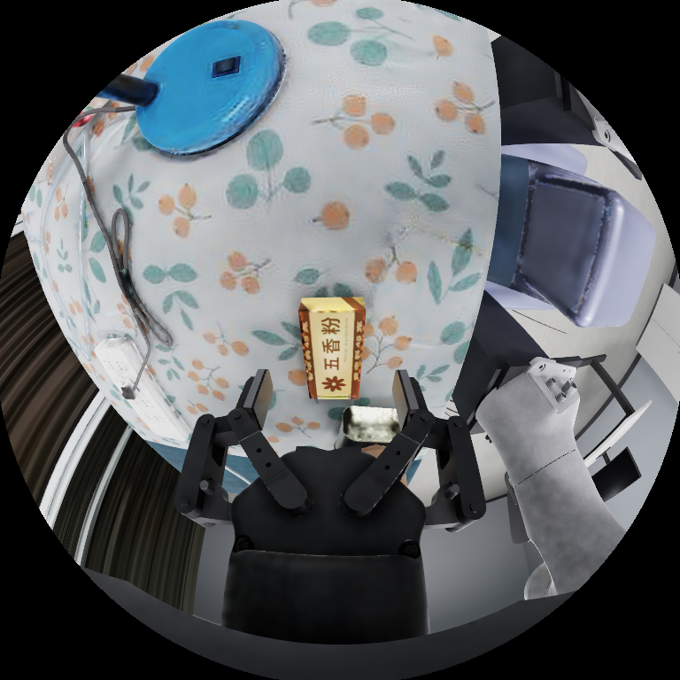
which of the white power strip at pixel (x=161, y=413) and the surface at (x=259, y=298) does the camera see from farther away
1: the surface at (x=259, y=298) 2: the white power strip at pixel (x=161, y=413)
2: the white power strip at pixel (x=161, y=413)
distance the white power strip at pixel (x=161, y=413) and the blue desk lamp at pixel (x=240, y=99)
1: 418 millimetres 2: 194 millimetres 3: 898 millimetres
1: 418 millimetres
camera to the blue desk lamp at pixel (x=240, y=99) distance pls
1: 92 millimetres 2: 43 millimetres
1: 92 millimetres
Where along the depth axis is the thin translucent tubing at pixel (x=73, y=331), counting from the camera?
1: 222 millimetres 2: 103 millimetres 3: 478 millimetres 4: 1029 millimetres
1: 222 millimetres
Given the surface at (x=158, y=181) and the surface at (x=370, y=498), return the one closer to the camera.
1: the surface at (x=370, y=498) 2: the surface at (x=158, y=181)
1: the surface at (x=370, y=498)
